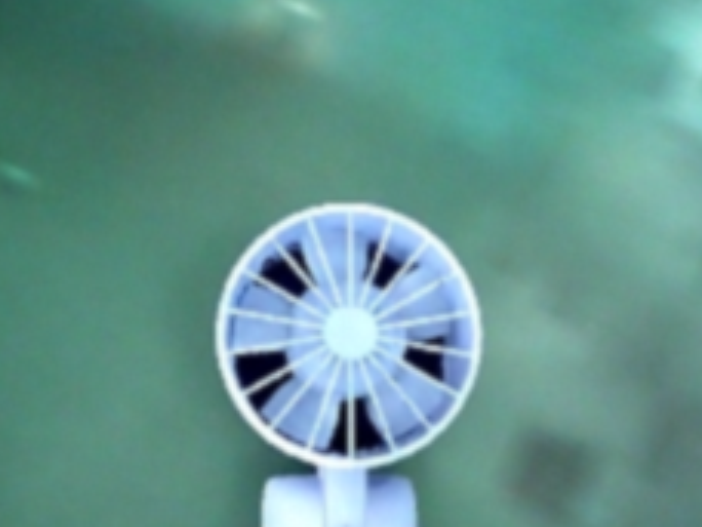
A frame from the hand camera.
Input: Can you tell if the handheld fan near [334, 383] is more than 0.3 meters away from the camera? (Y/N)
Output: N
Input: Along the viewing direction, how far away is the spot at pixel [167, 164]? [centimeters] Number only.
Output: 23.1
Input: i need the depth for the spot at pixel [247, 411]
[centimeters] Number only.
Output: 15.2
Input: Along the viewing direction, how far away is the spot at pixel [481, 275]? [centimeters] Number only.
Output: 22.4
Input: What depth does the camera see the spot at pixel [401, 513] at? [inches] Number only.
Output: 6.6
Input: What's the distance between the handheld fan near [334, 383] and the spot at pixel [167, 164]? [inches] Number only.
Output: 4.1
